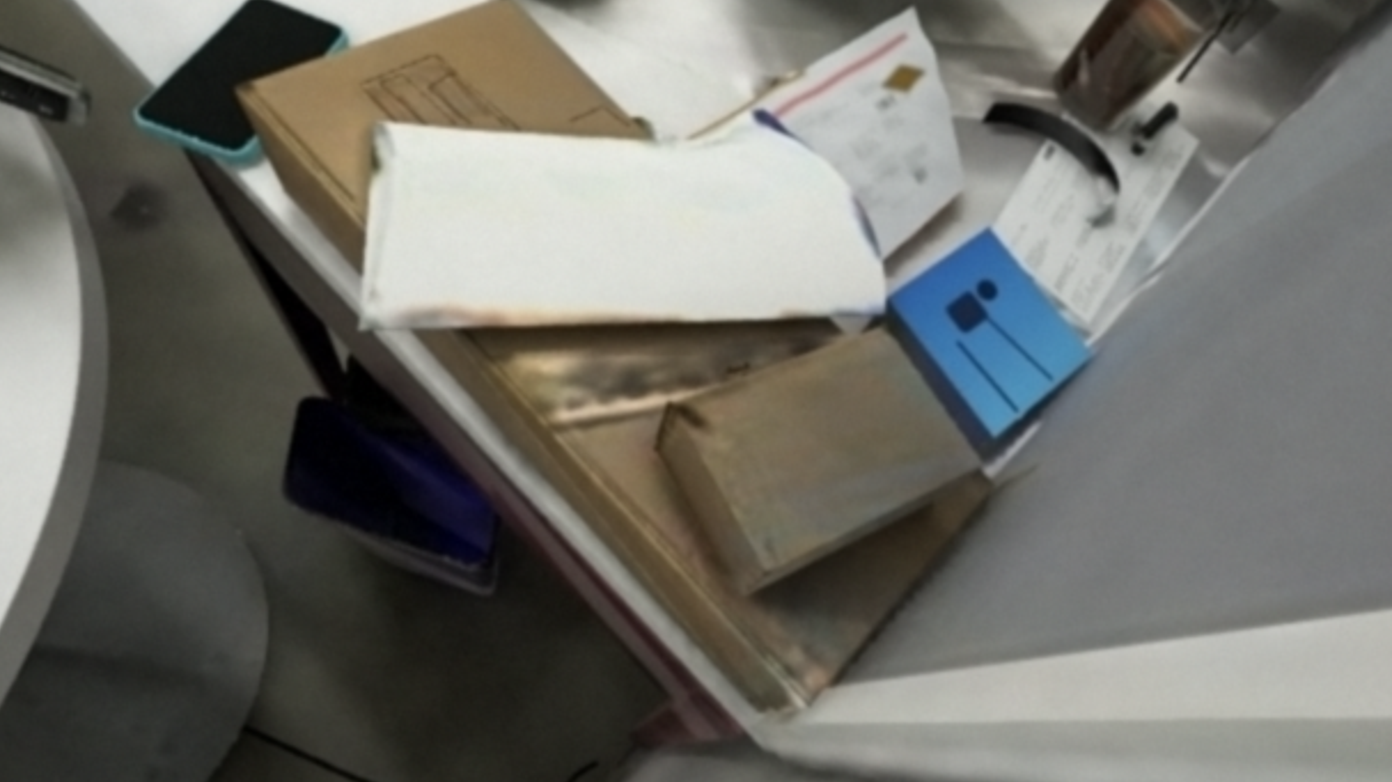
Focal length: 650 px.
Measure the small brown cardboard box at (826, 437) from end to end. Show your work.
Actual size ≈ 13.6 cm
Edges: (688, 507), (928, 387)
Apparent size = √((928 - 688)² + (507 - 387)²) = 268 px
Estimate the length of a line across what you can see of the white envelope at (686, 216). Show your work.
Actual size ≈ 28.6 cm
Edges: (367, 228), (864, 210)
Apparent size = √((864 - 367)² + (228 - 210)²) = 497 px
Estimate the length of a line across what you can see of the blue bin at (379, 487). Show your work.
Actual size ≈ 26.4 cm
Edges: (291, 441), (497, 560)
Apparent size = √((497 - 291)² + (560 - 441)²) = 238 px
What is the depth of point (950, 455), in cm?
31.8
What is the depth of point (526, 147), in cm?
36.6
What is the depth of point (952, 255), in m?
0.488
